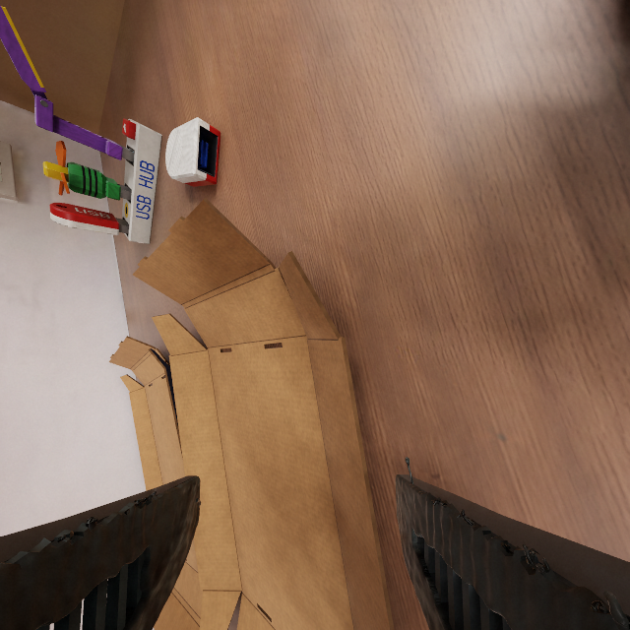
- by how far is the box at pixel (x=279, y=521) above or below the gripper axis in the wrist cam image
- Down 13.2 cm.
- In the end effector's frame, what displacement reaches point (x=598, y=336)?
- Right 11.6 cm; up 5.2 cm; forward 1.0 cm.
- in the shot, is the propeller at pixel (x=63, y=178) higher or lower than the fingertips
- Higher.
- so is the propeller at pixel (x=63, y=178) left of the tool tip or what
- Yes.
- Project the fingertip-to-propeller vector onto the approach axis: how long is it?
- Approximately 18.7 cm.
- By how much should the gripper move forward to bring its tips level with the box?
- Approximately 14.9 cm.
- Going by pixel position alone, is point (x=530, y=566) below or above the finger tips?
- Below.
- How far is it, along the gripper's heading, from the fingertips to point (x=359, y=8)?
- Approximately 4.3 cm.
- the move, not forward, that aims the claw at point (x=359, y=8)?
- Right 3.3 cm; up 25.1 cm.
